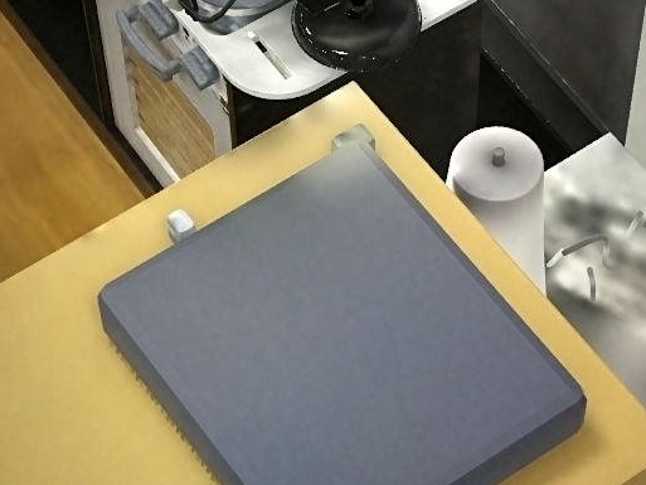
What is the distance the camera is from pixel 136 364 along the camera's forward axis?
139.1 cm

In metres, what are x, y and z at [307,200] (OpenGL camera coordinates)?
(-0.009, 0.025, -1.425)

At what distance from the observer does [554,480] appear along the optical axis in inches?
53.96

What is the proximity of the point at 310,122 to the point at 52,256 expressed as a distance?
0.188 metres

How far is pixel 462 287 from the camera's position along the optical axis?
4.557 ft

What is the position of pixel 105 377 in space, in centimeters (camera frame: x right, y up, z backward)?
(-13.0, -8.0, -141.4)

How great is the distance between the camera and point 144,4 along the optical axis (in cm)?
225.2

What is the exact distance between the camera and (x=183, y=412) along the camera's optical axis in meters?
1.356

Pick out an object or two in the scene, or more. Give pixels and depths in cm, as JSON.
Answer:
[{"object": "dark case", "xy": [440, 394], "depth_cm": 135.0}]

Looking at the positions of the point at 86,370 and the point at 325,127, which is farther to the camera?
the point at 325,127

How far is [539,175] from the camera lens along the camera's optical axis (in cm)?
159.1

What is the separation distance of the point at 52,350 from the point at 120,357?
0.136 feet

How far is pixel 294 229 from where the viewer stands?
4.637ft

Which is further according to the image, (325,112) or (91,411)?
(325,112)

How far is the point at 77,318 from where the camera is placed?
1.437m

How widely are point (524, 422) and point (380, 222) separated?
0.158 metres

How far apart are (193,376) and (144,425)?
5.7 cm

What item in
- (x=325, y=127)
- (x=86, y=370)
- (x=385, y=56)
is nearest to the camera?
(x=86, y=370)
